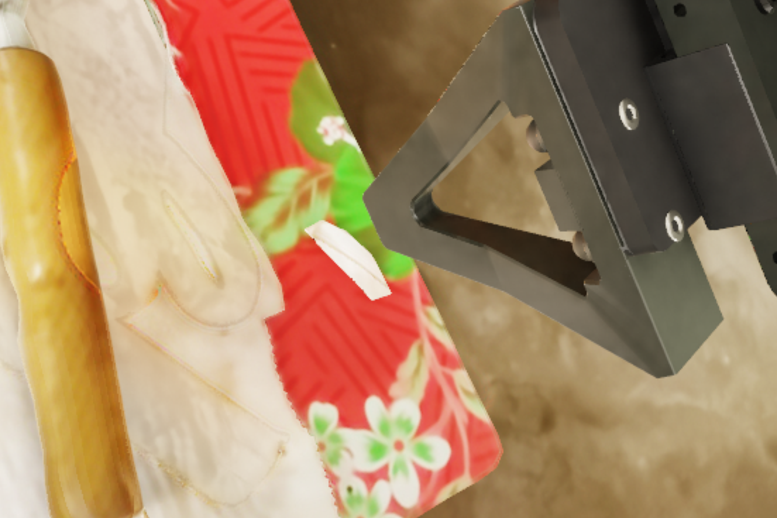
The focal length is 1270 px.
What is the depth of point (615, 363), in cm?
104.9
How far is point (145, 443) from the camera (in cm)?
40.1
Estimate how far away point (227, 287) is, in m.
0.44
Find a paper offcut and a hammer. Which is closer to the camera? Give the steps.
Paper offcut: pixel (363, 268), depth ≈ 48.9 cm
Hammer: pixel (99, 484), depth ≈ 36.3 cm
Compare the depths: 36.3 < 48.9
Closer to the camera: hammer
